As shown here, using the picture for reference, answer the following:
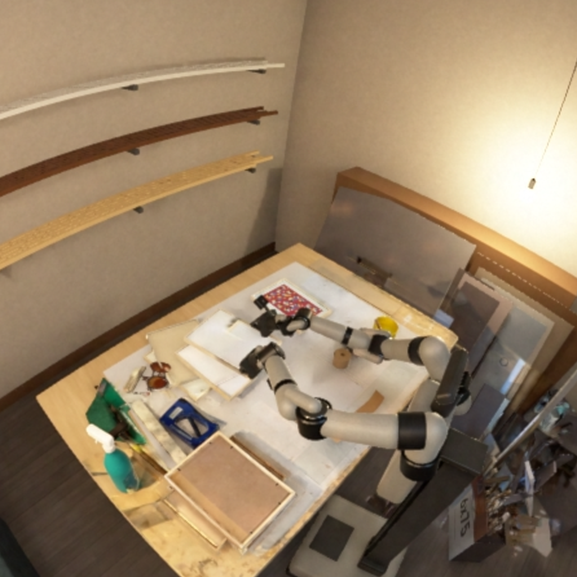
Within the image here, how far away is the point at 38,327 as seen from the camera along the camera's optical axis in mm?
2289

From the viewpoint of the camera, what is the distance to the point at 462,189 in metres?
2.502

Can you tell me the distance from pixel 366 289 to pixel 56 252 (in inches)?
69.15

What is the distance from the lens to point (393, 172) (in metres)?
2.797

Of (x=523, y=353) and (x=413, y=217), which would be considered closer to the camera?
(x=523, y=353)

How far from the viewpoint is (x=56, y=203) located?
205.4cm

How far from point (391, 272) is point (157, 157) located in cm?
165.9

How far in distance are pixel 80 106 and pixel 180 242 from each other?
1.298 m

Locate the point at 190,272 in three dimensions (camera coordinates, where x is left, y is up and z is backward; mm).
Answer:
(762, 134, -3222)

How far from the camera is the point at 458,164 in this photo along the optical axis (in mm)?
2451

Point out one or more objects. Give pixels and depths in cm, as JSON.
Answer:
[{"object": "teal spray bottle", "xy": [119, 470], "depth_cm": 101.0}]

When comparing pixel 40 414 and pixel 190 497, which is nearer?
pixel 190 497

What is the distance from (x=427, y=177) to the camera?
2640 mm

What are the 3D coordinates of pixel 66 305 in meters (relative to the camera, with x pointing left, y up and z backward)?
(1.408, -0.077, -2.410)

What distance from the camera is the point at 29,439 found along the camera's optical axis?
6.953ft

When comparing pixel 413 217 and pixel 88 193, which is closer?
pixel 88 193

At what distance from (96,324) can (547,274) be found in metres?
2.896

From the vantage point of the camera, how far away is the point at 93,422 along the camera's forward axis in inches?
50.17
